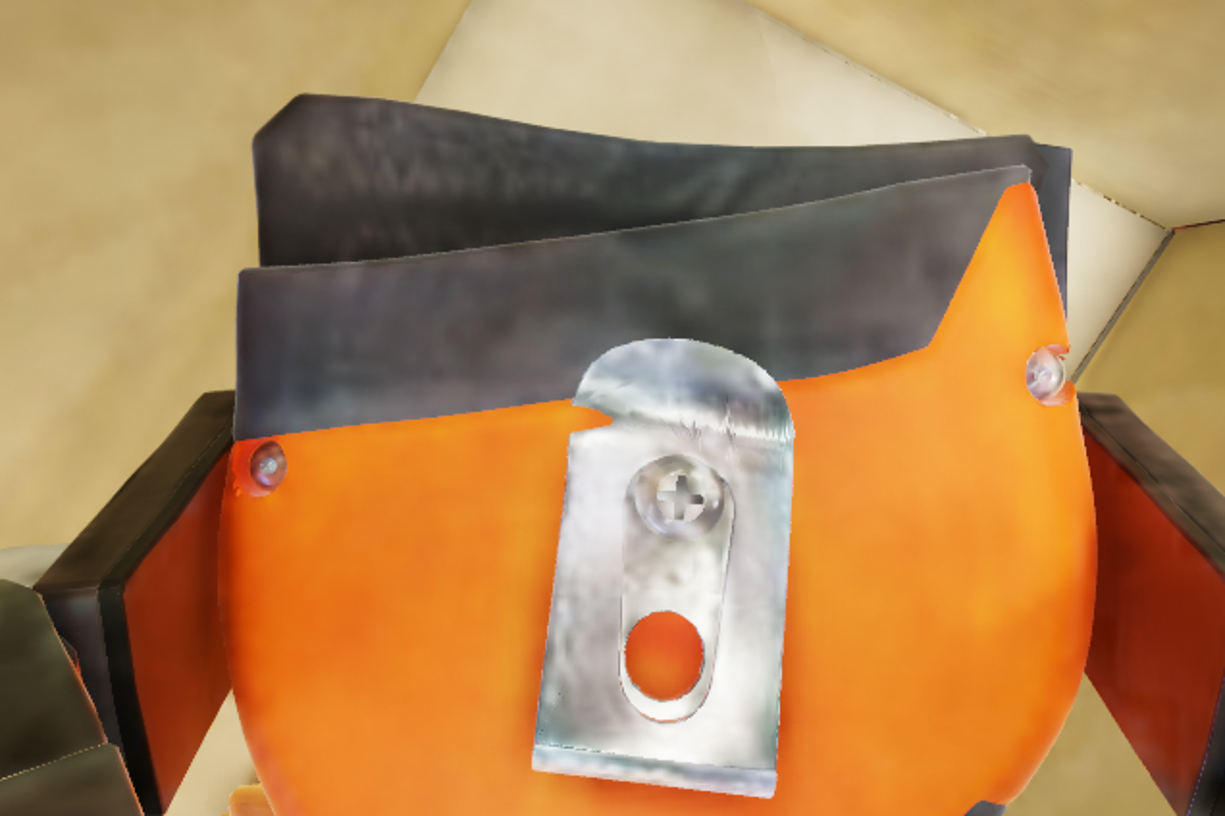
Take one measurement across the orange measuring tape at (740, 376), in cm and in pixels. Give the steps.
Actual size ≈ 7.6 cm
Edge pixels: (225, 483), (1095, 535)
Apparent size = sqrt((1095 - 225)^2 + (535 - 483)^2) = 872 px
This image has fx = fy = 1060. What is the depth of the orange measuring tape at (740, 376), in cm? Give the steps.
Distance = focal length * actual size / apparent size = 1060 * 7.6 / 872 = 9.2 cm
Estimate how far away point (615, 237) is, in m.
0.093
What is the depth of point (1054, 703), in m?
0.090
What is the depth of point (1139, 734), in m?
0.089
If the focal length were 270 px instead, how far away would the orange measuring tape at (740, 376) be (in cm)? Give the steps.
Distance = focal length * actual size / apparent size = 270 * 7.6 / 872 = 2.4 cm
